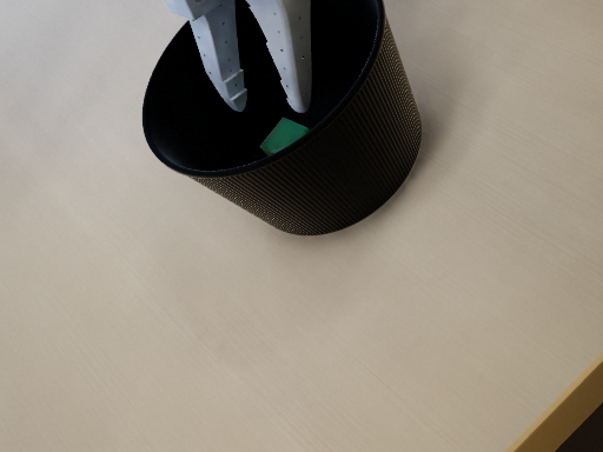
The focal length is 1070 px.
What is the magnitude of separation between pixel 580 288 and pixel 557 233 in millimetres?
31

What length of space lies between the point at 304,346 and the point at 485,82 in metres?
0.16

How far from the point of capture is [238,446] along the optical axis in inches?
19.17

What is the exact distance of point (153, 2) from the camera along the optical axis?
71.3 cm

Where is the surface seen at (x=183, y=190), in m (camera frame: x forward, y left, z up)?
(0.599, 0.066, 0.020)

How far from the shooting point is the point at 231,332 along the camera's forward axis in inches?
20.69

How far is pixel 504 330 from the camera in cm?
45.3

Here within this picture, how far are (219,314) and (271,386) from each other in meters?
0.06

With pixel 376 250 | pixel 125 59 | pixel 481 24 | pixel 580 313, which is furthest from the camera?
pixel 125 59

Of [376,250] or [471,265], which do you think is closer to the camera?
[471,265]

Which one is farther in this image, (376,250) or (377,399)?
(376,250)

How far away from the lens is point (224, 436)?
1.620 feet

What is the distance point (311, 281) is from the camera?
51.8 cm

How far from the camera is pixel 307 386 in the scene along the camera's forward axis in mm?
486

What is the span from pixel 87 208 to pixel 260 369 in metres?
0.18

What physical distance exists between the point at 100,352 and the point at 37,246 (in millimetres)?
104

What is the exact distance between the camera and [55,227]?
635 millimetres

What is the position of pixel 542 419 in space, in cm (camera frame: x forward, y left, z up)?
(42.3, -9.5, -7.7)

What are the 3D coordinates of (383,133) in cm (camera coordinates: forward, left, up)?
(48.7, -3.7, 4.2)

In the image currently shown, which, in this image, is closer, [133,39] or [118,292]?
[118,292]

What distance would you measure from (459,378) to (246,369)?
0.11 metres

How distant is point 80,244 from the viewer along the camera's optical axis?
61.6 cm

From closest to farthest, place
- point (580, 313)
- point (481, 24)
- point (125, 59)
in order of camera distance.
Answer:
point (580, 313) → point (481, 24) → point (125, 59)
